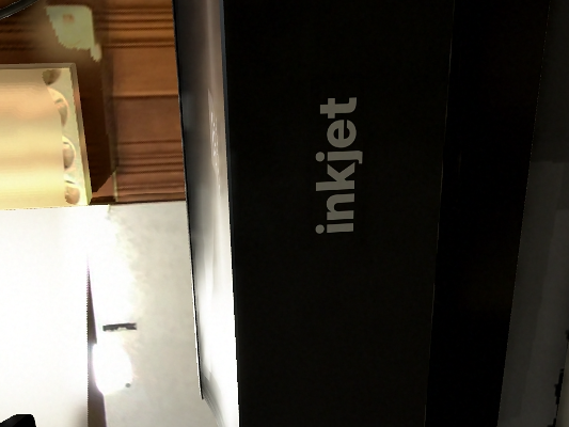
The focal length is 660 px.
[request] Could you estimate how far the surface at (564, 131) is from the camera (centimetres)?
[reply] Roughly 19.1 centimetres
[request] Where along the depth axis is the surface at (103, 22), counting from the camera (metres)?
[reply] Roughly 0.655 metres
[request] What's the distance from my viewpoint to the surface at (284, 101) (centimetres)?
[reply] Roughly 16.2 centimetres
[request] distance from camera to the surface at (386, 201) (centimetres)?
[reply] Roughly 17.4 centimetres
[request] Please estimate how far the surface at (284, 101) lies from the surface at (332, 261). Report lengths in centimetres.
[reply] Roughly 4.5 centimetres
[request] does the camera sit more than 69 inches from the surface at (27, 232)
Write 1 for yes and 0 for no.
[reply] 0
